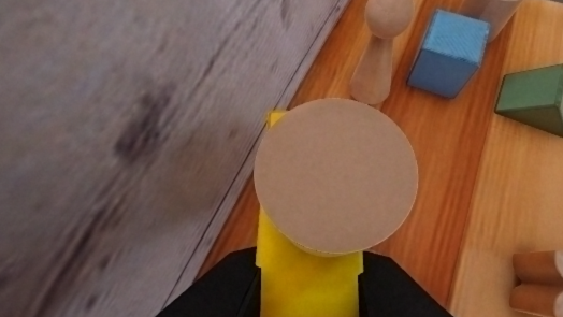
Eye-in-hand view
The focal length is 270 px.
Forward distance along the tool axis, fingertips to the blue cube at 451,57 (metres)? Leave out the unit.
0.063
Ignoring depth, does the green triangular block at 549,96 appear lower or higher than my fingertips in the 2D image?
higher
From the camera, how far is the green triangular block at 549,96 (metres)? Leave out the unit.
0.136
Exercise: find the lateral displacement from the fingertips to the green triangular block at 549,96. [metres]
right: 0.119
